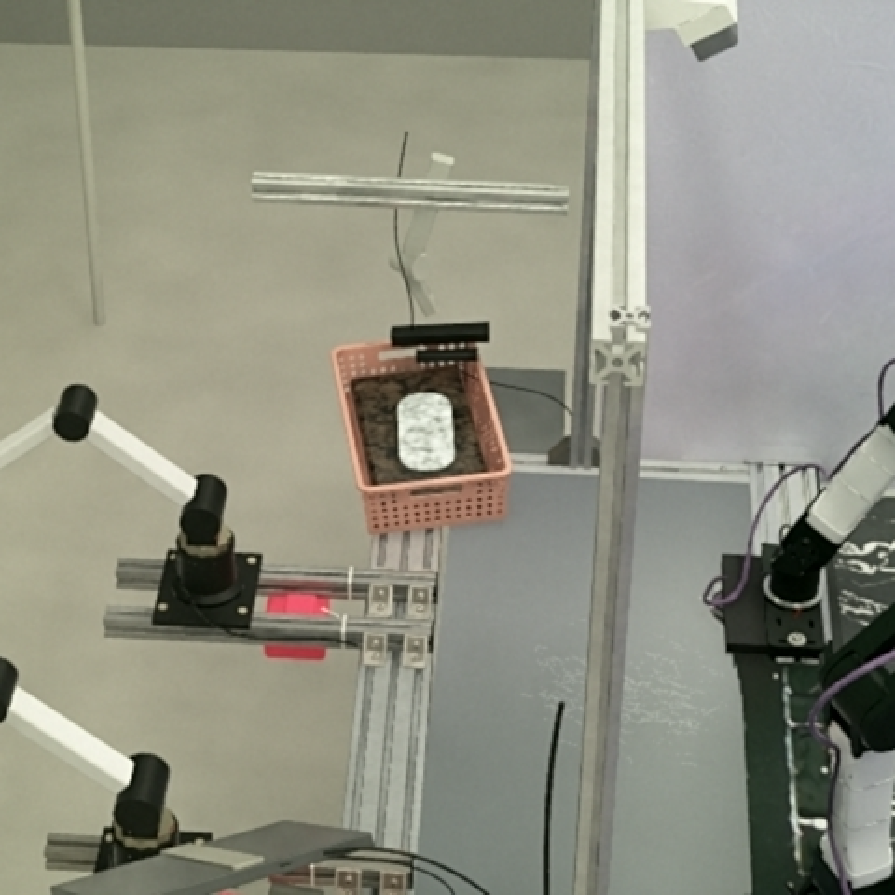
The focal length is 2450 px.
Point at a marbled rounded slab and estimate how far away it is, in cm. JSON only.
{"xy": [435, 452], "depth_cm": 328.8}
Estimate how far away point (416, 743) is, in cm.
291.8
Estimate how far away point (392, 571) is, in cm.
313.2
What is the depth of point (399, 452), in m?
3.317
